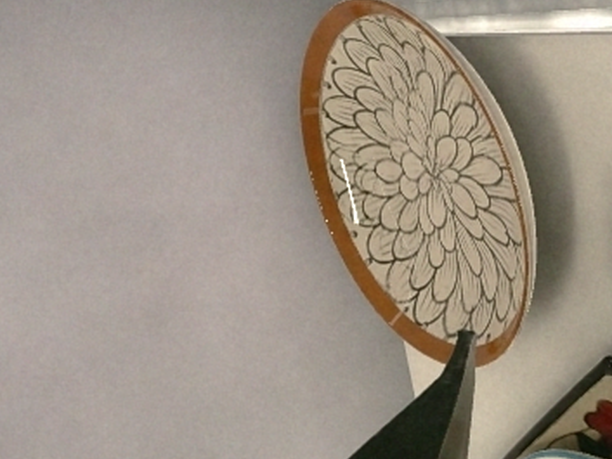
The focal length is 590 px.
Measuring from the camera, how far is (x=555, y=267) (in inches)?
10.94

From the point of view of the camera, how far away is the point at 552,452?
28.0cm

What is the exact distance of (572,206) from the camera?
252 millimetres

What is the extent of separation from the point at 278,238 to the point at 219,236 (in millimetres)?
40

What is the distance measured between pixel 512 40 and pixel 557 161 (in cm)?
6.0

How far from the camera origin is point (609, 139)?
0.715 ft

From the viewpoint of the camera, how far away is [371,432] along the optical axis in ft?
1.791

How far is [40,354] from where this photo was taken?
429 mm

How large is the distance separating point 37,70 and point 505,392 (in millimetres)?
322

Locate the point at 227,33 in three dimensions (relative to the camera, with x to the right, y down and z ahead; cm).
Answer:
(-4.2, -12.9, 42.0)

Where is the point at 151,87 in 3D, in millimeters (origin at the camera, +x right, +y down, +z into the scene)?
(-82, -89, 412)

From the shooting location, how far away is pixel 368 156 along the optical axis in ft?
1.284

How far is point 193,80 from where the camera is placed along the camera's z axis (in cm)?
42.0

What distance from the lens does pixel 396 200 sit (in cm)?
38.5

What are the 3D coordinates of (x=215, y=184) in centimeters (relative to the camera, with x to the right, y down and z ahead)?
(-4.9, -3.2, 44.2)
